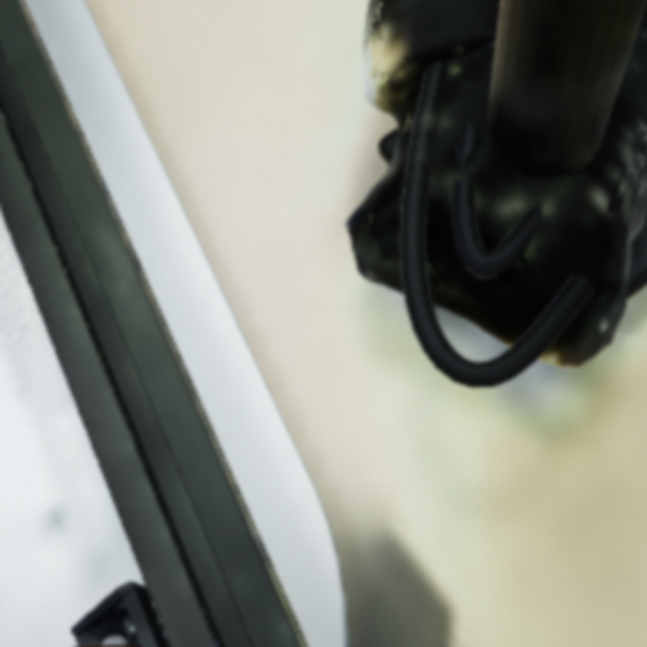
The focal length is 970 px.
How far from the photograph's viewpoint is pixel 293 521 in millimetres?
242

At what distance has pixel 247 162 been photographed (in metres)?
0.29

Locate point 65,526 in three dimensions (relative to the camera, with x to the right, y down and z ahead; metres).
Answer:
(-0.064, 0.051, 0.247)

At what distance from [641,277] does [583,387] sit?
33 millimetres

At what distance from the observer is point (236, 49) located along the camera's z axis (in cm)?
30.5

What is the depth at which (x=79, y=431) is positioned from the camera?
10.05 inches

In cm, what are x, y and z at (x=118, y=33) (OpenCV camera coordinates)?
(-6.5, -9.2, 31.1)

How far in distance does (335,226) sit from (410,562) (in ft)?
0.32

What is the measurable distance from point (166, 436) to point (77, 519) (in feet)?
0.14

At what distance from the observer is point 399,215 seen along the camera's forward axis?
23.2cm

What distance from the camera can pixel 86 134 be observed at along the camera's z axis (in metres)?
0.29

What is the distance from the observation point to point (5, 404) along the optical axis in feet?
0.85

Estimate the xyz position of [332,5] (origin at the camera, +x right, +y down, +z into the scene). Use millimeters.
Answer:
(3, -102, 308)

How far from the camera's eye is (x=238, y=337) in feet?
0.85

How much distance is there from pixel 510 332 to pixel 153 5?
0.17 m

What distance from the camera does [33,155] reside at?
265 millimetres
